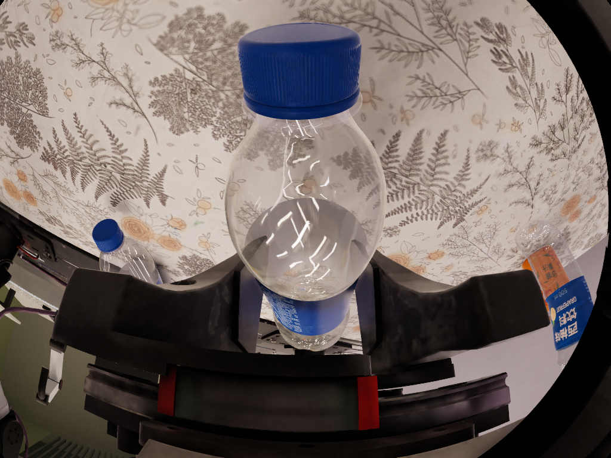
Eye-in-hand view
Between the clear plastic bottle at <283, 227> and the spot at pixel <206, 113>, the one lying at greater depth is the spot at pixel <206, 113>.
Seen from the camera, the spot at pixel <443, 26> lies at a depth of 10.6cm.
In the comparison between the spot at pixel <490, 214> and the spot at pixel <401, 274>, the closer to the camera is the spot at pixel <401, 274>.
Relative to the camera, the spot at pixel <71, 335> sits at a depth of 3.0cm.
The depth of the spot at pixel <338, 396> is 3.0cm.
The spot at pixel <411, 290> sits 6.9cm from the camera.
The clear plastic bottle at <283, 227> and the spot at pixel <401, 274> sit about 4.9cm from each other.
